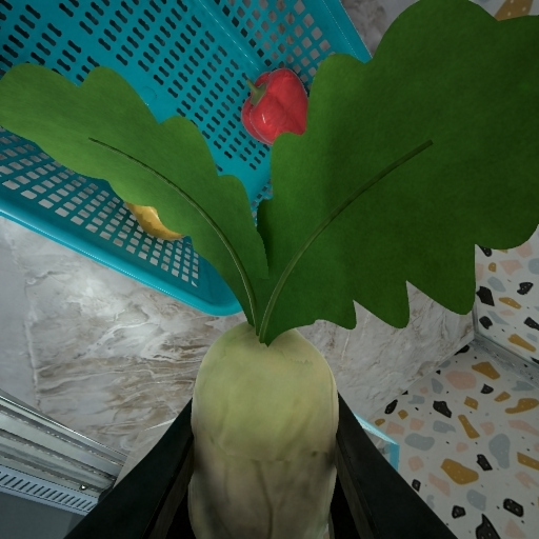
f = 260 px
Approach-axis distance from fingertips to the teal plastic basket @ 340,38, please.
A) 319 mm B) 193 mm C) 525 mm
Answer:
B) 193 mm
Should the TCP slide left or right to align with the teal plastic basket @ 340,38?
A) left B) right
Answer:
B) right
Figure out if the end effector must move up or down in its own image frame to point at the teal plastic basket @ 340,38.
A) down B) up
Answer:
B) up
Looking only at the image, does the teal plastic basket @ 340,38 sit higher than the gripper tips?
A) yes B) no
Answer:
A) yes
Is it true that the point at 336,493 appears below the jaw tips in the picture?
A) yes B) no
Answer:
A) yes
